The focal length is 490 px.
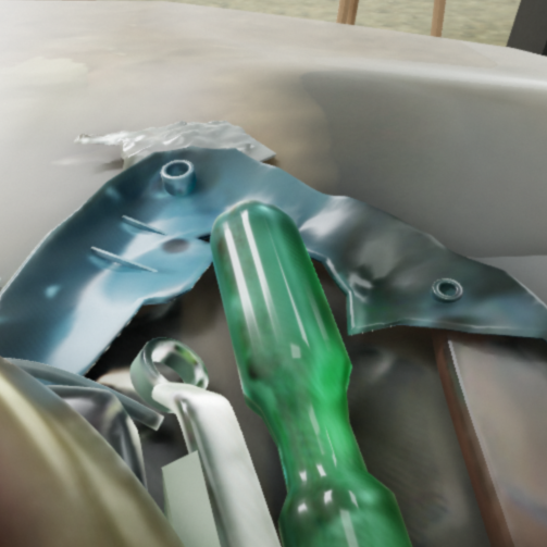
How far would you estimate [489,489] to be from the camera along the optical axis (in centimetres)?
10.5

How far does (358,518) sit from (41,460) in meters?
0.06

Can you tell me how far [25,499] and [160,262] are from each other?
12.2 cm

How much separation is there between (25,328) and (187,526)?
0.09 metres

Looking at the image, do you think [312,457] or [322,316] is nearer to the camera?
[312,457]

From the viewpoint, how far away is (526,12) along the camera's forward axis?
1.663 feet

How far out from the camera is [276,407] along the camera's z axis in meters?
0.10

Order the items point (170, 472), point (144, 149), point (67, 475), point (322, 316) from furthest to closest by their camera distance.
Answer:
point (144, 149), point (322, 316), point (170, 472), point (67, 475)

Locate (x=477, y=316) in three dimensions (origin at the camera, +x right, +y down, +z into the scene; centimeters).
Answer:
(5.3, 1.1, 12.9)

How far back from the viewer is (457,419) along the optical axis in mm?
119

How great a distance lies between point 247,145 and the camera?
20.6cm

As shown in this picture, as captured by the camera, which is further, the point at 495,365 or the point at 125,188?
the point at 125,188

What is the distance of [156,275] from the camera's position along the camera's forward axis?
0.501ft

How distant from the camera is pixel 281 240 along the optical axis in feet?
0.43

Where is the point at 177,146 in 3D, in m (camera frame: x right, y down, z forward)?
(-0.040, -0.052, 0.202)

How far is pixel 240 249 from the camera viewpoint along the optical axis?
0.426 ft

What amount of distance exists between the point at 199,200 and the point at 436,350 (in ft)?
0.32
